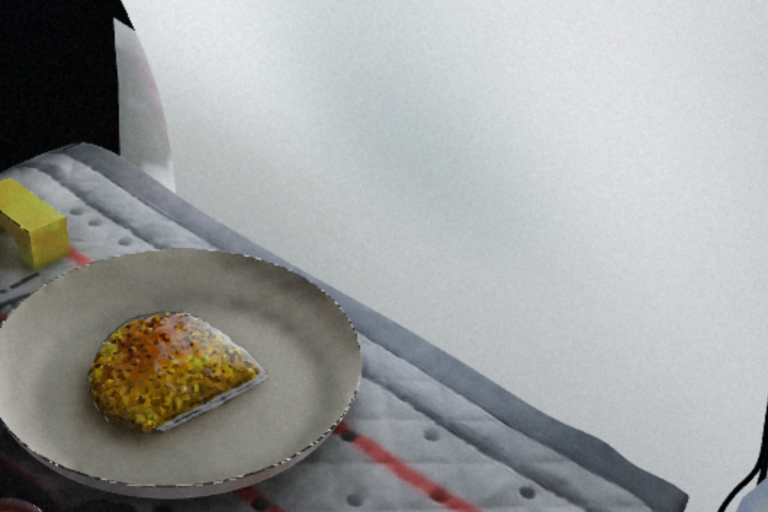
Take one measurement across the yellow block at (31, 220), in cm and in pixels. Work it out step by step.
Physical size ≈ 3.0 cm
Endpoints: (12, 236), (50, 206)
Size in the image = √((50 - 12)² + (236 - 206)²) = 48 px
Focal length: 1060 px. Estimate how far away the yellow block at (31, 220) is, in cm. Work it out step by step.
Depth = focal length · physical size / size in the image = 1060 · 3.0 / 48 = 66.2 cm
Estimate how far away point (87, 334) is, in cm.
62.0
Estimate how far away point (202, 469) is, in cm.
55.2
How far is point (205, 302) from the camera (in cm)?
65.6
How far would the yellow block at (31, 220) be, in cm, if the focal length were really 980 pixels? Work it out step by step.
Depth = focal length · physical size / size in the image = 980 · 3.0 / 48 = 61.2 cm
